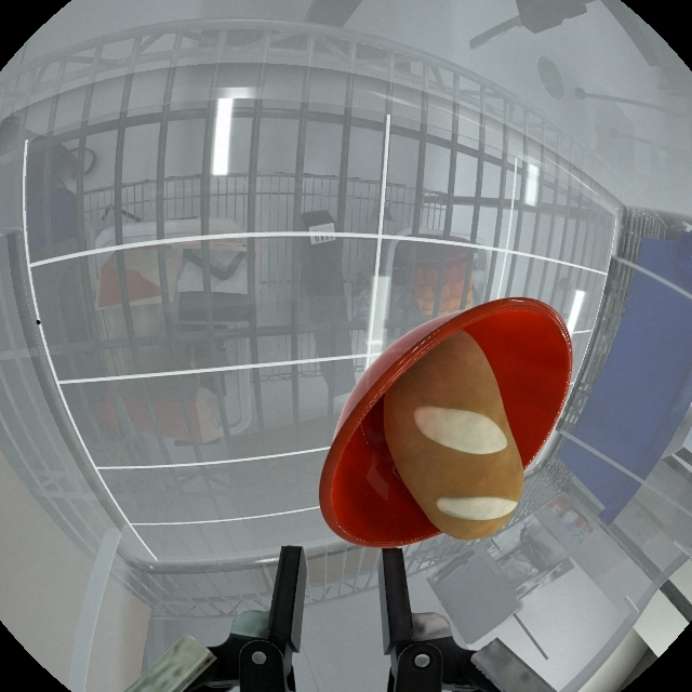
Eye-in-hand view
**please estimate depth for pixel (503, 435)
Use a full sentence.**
The distance from the camera to pixel (503, 435) is 12.6 cm.

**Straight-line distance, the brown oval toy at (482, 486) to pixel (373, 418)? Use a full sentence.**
The brown oval toy at (482, 486) and pixel (373, 418) sit about 7.4 cm from each other.

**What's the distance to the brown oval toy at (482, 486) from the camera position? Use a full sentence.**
The camera's distance to the brown oval toy at (482, 486) comes out to 12.4 cm.

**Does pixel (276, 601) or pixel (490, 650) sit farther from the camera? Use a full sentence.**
Of pixel (276, 601) and pixel (490, 650), the one sitting further away is pixel (276, 601).

